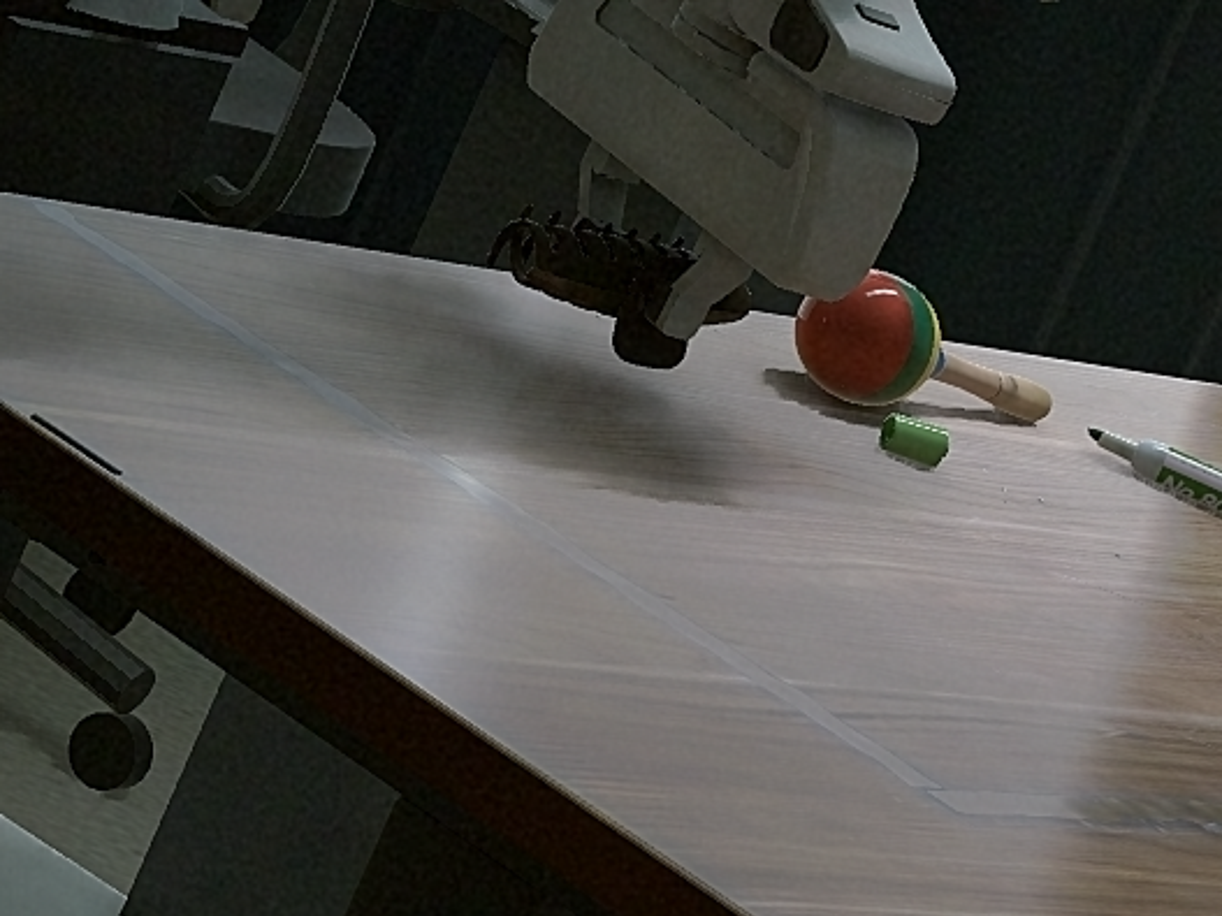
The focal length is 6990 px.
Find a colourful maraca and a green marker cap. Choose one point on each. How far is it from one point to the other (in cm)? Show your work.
Colourful maraca: at (845, 353), depth ~ 291.4 cm
Green marker cap: at (917, 444), depth ~ 288.8 cm
Difference across the image ~ 4.9 cm
Depth difference = 291.4 - 288.8 = 2.6 cm
Total distance = sqrt(difference across the image**2 + depth difference**2) = sqrt(4.9**2 + 2.6**2) = 5.5 cm
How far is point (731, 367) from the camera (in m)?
2.915
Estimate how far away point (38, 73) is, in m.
2.973
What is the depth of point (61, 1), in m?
2.977
